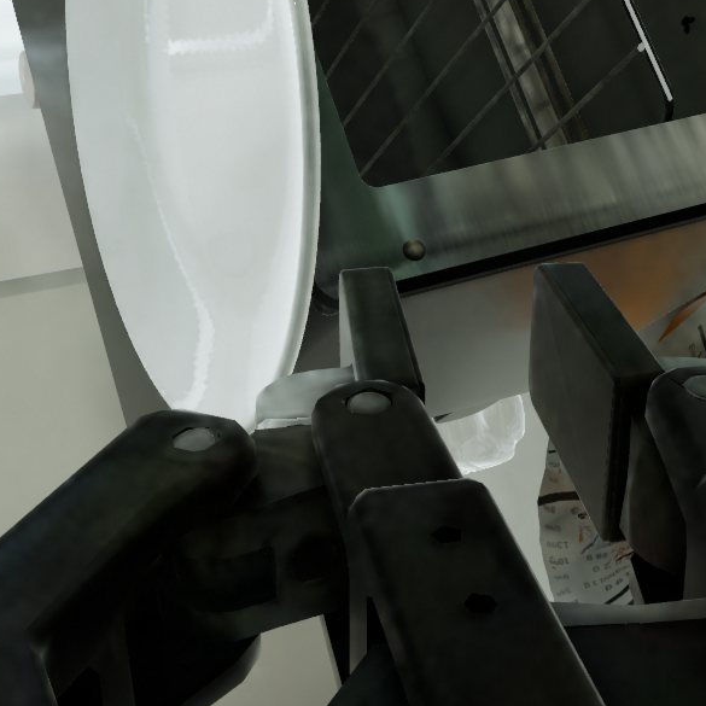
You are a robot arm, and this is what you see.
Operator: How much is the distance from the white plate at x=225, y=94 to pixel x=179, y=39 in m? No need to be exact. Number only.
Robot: 0.03
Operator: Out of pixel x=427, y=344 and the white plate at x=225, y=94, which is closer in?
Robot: white plate at x=225, y=94
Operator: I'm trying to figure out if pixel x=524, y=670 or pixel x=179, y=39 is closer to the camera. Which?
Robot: pixel x=524, y=670
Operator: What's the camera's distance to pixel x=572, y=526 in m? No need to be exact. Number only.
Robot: 0.42
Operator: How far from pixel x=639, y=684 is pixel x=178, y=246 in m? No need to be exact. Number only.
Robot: 0.26
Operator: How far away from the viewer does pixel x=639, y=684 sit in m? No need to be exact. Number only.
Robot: 0.09
